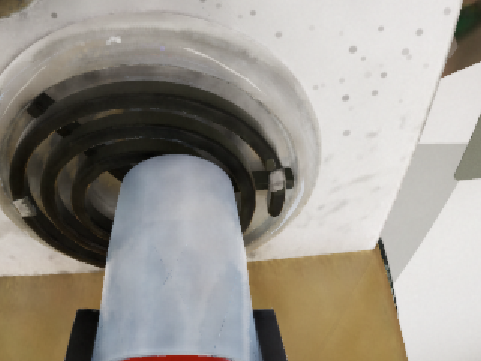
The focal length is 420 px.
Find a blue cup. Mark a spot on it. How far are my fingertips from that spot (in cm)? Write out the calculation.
Where the fingertips would meet: at (177, 322), depth: about 12.3 cm
Blue cup: at (191, 307), depth: about 9.4 cm
Ahead = object depth - fingertip depth = 9.4 - 12.3 = -2.9 cm
Right of the fingertips: about 0.3 cm
Down from the fingertips: about -1.1 cm
Straight-line distance = sqrt(ahead^2 + right^2 + down^2) = sqrt((-2.9)^2 + 0.3^2 + (-1.1)^2) = 3.1 cm
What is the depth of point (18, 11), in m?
0.104
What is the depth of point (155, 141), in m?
0.135
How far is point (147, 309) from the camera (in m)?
0.095
